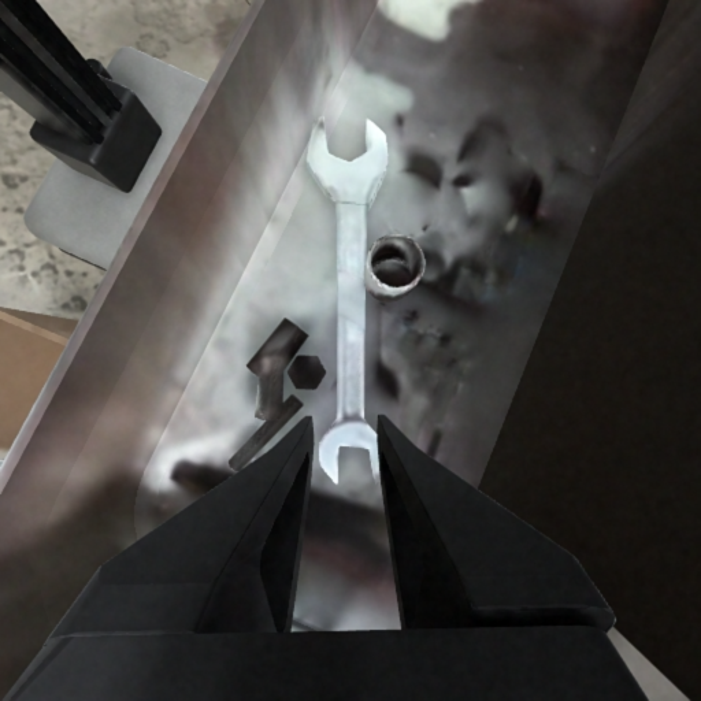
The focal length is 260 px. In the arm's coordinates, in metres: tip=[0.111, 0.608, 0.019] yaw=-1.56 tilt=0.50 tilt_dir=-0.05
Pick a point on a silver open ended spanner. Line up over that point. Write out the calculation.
Silver open ended spanner: pixel (347, 197)
Where the gripper would land: (344, 420)
Error right in the picture ≈ 0.002 m
Error up in the picture ≈ 0.111 m
Picture right, in the arm's axes = (cos(yaw), sin(yaw)) = (cos(-1.56), sin(-1.56)) = (0.011, -1.000)
Picture up, in the arm's axes = (-sin(yaw), cos(yaw)) = (1.000, 0.011)
Move = error right · picture right + error up · picture up = 0.002 · (0.011, -1.000) + 0.111 · (1.000, 0.011) = (0.111, -0.001) m
Goal = tip + move = (0.111, 0.608) + (0.111, -0.001) = (0.222, 0.607) m
Length of the move = √(0.111² + (-0.001)²) = 0.111 m
Lined up before the move (within 0.02 m)? 0.111 ≥ 0.02, so no
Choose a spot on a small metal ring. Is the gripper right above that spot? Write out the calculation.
Small metal ring: pixel (390, 278)
Where the gripper would land: (344, 420)
Error right in the picture ≈ 0.024 m
Error up in the picture ≈ 0.070 m
Picture right, in the arm's axes = (cos(yaw), sin(yaw)) = (cos(-1.56), sin(-1.56)) = (0.011, -1.000)
Picture up, in the arm's axes = (-sin(yaw), cos(yaw)) = (1.000, 0.011)
Move = error right · picture right + error up · picture up = 0.024 · (0.011, -1.000) + 0.070 · (1.000, 0.011) = (0.070, -0.023) m
Goal = tip + move = (0.111, 0.608) + (0.070, -0.023) = (0.181, 0.585) m
Length of the move = √(0.070² + (-0.023)²) = 0.074 m
Lined up (within 0.02 m)? 0.074 ≥ 0.02, so no
